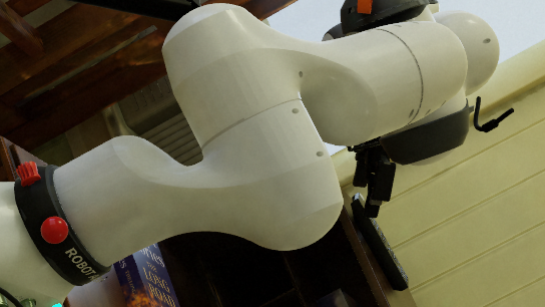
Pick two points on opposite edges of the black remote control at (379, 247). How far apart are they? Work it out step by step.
Physical size: about 16.4 cm
Edge pixels: (351, 197), (403, 289)
Size in the image = sqrt((403 - 351)^2 + (289 - 197)^2) = 106 px
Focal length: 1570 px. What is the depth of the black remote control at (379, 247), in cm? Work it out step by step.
Depth = focal length * physical size / size in the image = 1570 * 16.4 / 106 = 242.9 cm
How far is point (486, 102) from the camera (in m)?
2.687
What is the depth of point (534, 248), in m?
2.588
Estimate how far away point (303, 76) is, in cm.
154.8
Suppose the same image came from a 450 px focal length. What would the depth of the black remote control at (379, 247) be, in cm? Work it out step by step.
Depth = focal length * physical size / size in the image = 450 * 16.4 / 106 = 69.6 cm
